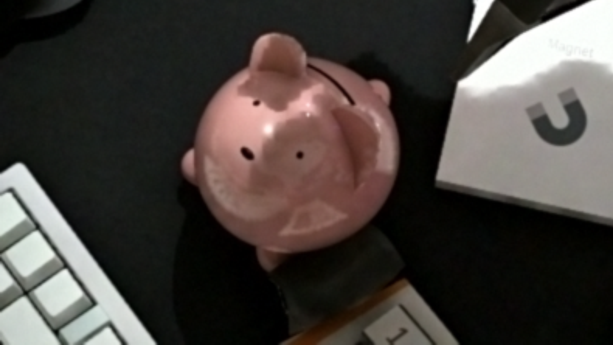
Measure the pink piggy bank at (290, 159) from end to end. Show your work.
Actual size ≈ 8.0 cm
Opposite edges: (232, 233), (358, 74)
Apparent size = √((358 - 232)² + (233 - 74)²) = 203 px
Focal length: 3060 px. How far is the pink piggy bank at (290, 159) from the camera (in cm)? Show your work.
Depth = focal length · actual size / apparent size = 3060 · 8.0 / 203 = 120.6 cm
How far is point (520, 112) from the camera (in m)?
1.23
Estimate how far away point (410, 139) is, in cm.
123.8
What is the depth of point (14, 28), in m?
1.25
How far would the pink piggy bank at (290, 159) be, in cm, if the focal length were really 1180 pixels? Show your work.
Depth = focal length · actual size / apparent size = 1180 · 8.0 / 203 = 46.5 cm
